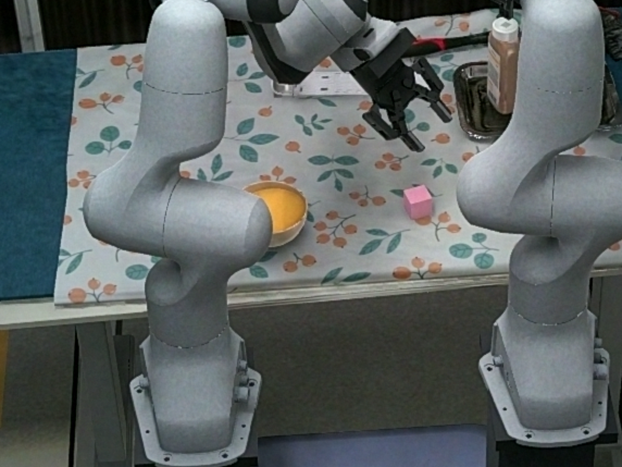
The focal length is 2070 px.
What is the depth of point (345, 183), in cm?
328.1
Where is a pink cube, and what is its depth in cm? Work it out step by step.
Pixel: (413, 201)
Edges: (413, 187), (422, 217)
Size in pixels = sqrt((422 - 413)^2 + (217 - 187)^2) = 31 px
Actual size ≈ 4.9 cm
Depth = focal length * actual size / size in pixels = 2070 * 4.9 / 31 = 327.2 cm
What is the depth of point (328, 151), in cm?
333.7
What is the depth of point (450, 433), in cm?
339.4
